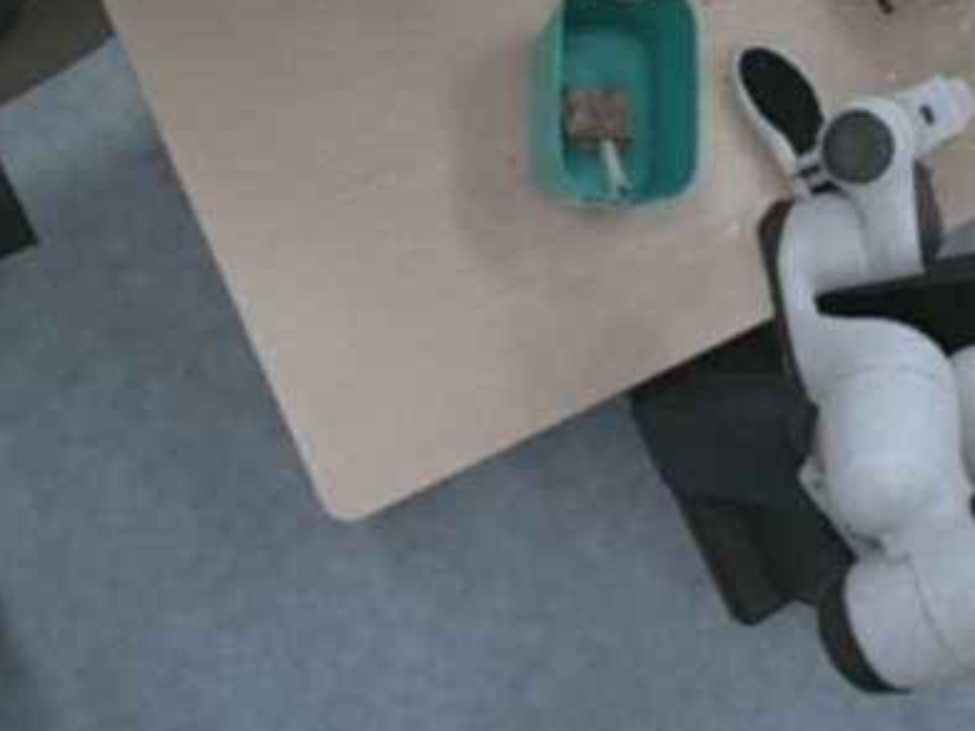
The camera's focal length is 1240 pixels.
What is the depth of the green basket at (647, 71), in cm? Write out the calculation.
Real size ≈ 19.5 cm
Opposite edges: (531, 91), (700, 91)
Size in the image = 700 − 531 = 169 px
Distance = focal length × real size / size in the image = 1240 × 19.5 / 169 = 143.1 cm
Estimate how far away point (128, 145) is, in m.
2.048
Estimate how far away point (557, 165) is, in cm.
134.1
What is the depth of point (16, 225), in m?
1.977
